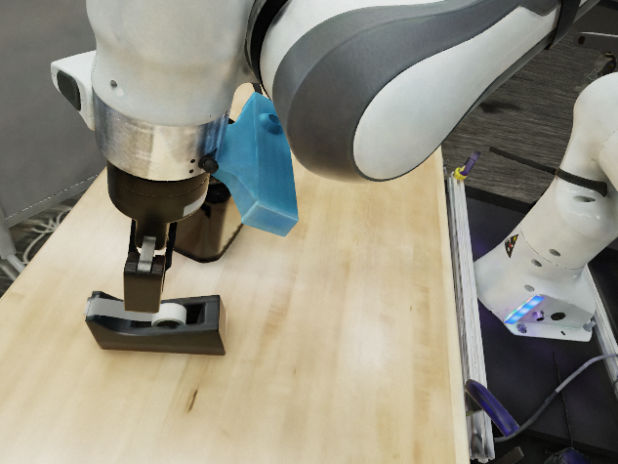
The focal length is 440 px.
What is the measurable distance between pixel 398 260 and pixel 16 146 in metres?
1.122

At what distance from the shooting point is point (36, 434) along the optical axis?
0.453 meters

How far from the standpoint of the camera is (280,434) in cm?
51.5

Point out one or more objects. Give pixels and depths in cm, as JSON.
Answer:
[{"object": "black tape dispenser", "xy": [198, 315], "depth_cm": 54.8}]

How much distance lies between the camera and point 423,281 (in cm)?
71.5

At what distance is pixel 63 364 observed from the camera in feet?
1.637

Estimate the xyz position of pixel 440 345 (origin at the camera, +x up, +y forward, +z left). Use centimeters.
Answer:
(-16.1, 64.8, -18.9)

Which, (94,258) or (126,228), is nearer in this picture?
(94,258)

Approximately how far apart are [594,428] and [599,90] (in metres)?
0.478

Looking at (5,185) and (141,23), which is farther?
(5,185)

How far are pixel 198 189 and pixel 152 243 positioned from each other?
58 millimetres

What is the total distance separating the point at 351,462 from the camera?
0.516 meters

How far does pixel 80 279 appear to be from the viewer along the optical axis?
56.5 centimetres

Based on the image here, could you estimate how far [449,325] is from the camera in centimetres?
67.4

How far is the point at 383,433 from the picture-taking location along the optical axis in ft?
1.793

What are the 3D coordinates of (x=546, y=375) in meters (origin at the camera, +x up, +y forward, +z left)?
(-0.218, 0.696, -0.364)

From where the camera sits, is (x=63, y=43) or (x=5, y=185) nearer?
(x=63, y=43)

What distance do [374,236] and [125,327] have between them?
41.6cm
